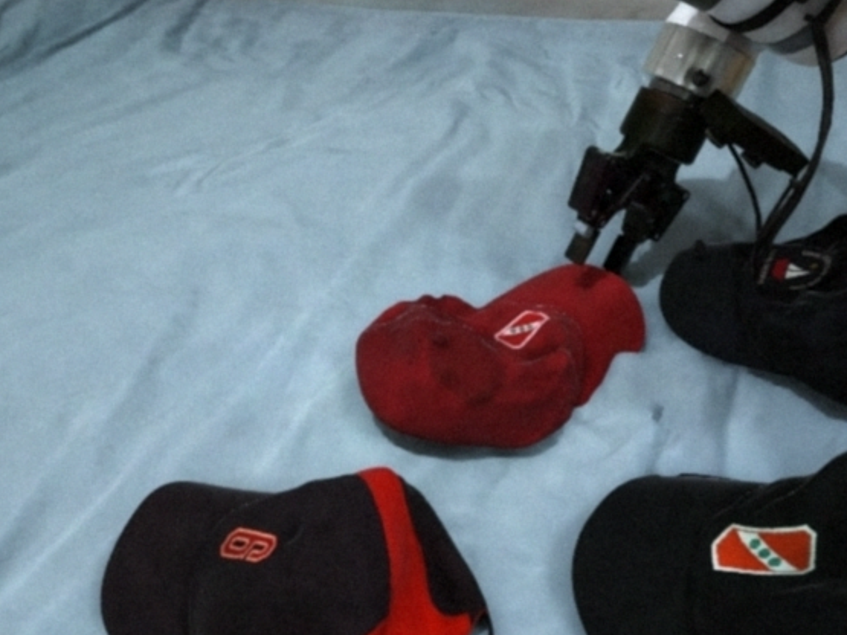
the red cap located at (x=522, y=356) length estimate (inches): 10.1
